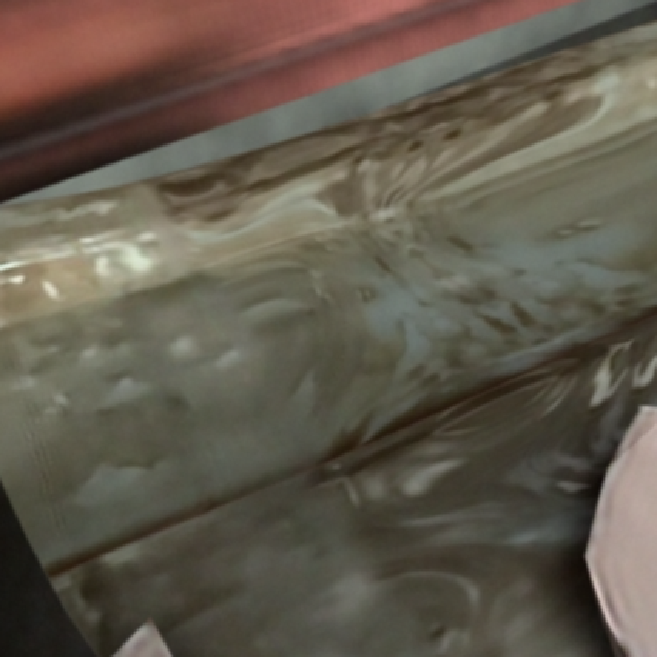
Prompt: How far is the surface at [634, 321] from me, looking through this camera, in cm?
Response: Maybe 24.5 cm.

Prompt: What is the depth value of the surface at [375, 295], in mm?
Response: About 274 mm.

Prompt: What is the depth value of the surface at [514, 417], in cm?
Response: The camera is 20.4 cm from the surface at [514, 417].

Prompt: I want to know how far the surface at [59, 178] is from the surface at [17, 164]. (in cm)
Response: My estimate is 2.0 cm.

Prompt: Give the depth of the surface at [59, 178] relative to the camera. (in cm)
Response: I'd estimate 40.1 cm.

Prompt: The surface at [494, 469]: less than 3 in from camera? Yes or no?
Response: no

